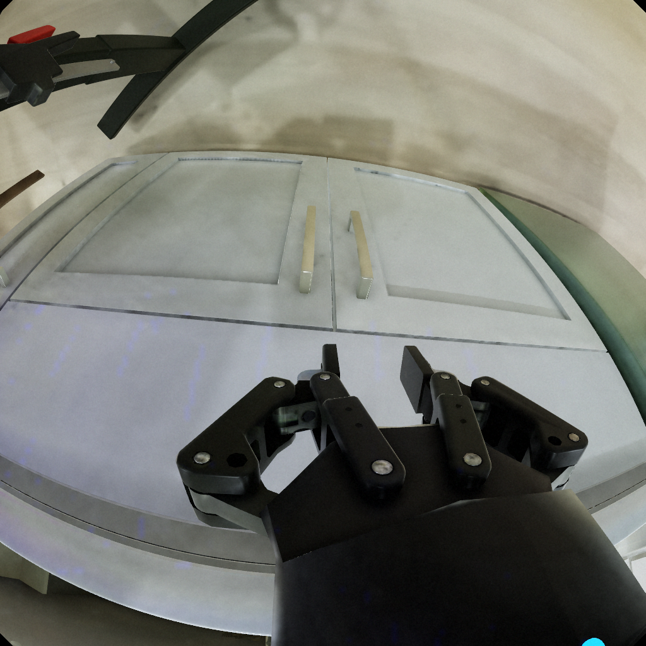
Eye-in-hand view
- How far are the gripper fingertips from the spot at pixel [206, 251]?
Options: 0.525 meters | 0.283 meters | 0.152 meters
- 0.283 meters
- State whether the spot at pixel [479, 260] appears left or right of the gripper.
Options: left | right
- right
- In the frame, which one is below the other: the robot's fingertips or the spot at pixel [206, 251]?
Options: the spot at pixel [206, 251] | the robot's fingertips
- the robot's fingertips
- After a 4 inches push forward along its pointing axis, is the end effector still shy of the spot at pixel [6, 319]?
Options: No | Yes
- No
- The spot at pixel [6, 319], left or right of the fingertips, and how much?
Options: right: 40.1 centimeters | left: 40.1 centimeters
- left: 40.1 centimeters
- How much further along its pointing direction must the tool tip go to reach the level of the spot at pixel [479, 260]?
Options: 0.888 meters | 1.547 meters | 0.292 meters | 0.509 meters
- 0.292 meters
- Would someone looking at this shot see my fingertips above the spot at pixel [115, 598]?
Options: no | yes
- yes
